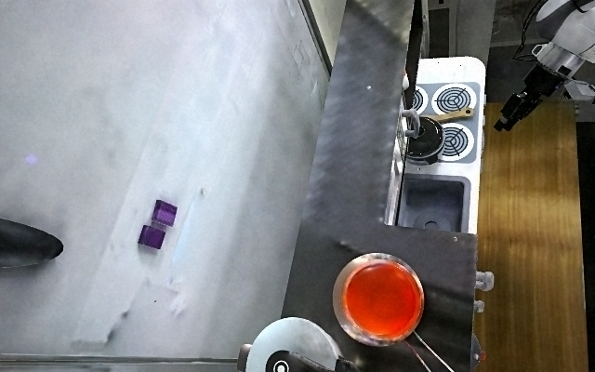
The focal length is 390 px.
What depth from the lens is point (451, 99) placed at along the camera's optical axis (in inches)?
43.77

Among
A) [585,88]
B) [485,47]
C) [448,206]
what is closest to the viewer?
[585,88]

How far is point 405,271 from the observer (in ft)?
1.838

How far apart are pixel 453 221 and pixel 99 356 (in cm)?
86.4

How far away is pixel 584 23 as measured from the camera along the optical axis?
2.476 ft

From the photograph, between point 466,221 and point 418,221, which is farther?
point 418,221

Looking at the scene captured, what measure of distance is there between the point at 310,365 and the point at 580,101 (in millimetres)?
1769

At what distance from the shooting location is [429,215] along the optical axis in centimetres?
107.1

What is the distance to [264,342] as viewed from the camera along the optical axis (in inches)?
21.77

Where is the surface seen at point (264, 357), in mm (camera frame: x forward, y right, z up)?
(542, -46, -239)

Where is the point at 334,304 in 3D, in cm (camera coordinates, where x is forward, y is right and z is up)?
(60.7, 5.7, -18.5)

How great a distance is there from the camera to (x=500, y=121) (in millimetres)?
997

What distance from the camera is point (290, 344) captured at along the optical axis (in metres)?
0.535

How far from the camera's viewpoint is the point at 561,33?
0.780 metres

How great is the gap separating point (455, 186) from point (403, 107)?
36.7cm

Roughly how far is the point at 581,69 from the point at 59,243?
1.797 meters

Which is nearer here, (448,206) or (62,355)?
(62,355)

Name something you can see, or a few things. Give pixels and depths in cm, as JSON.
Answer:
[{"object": "large grey pot", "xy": [242, 357], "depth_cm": 56.6}, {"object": "wooden utensil", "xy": [442, 119], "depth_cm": 108.6}, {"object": "orange bowl", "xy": [394, 296], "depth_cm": 60.0}, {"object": "purple block", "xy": [167, 211], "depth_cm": 69.7}, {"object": "dark grey bar", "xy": [32, 249], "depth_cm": 46.3}]
